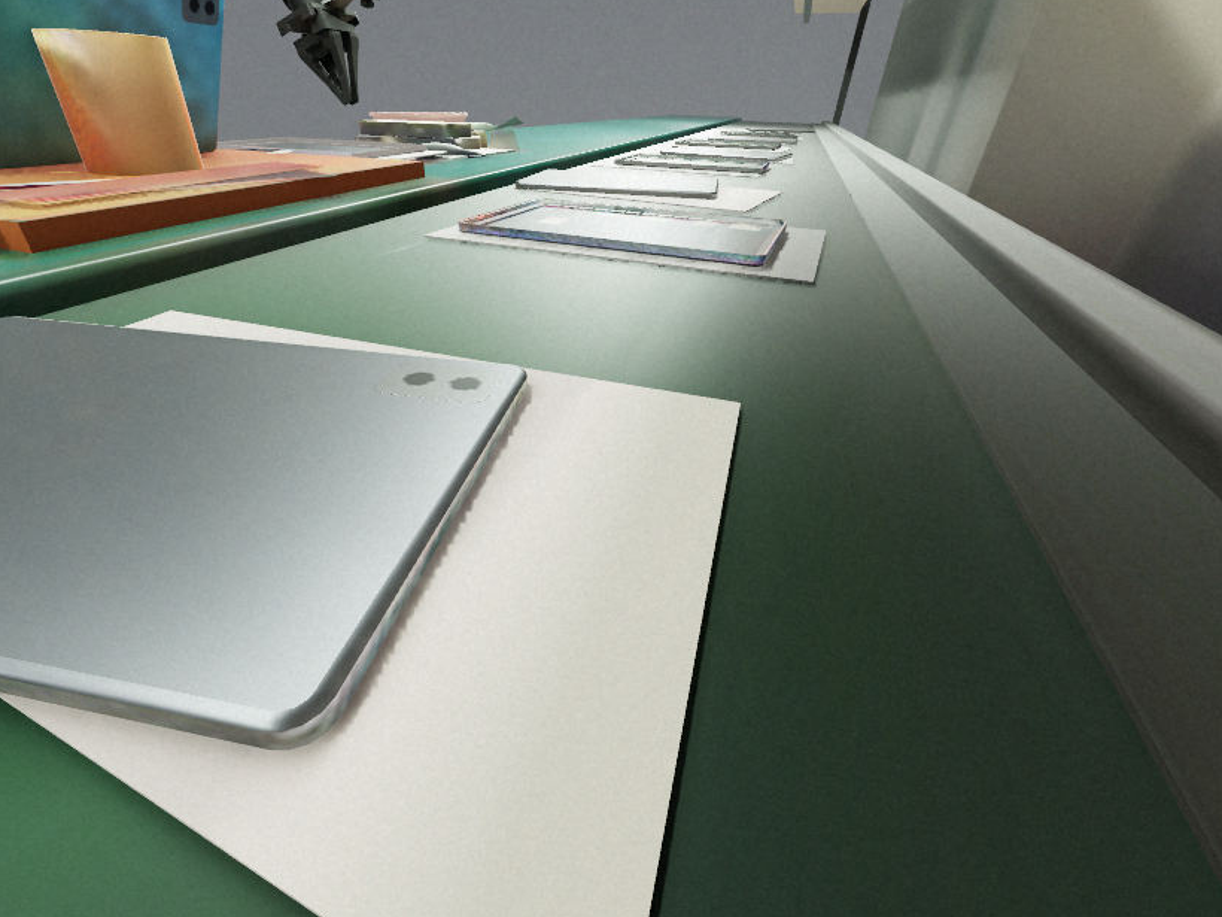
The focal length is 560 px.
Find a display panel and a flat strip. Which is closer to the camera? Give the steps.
Display panel: pixel (698, 236), depth ≈ 48.6 cm
Flat strip: pixel (38, 197), depth ≈ 36.3 cm
Comparison: 36.3 < 48.6
Closer to the camera: flat strip
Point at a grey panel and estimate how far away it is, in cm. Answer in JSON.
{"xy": [267, 464], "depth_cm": 16.4}
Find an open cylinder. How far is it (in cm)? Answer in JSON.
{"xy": [134, 118], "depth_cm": 46.2}
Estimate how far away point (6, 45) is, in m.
0.444
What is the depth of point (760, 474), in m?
0.186
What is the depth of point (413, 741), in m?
0.103
